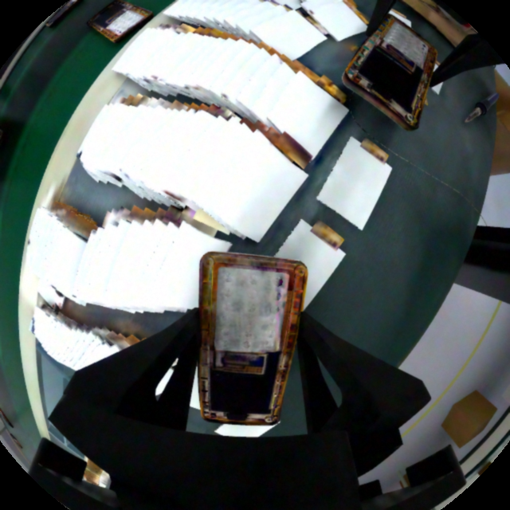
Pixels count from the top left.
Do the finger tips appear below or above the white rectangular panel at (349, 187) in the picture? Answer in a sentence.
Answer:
In the picture, the finger tips are below the white rectangular panel at (349, 187).
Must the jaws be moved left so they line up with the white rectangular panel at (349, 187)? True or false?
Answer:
False.
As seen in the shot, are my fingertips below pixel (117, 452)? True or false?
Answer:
False.
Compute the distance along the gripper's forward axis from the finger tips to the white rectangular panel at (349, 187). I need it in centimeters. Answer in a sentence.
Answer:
Moving straight along its axis, the tool tip reaches the level of the white rectangular panel at (349, 187) after 5.7 centimeters.
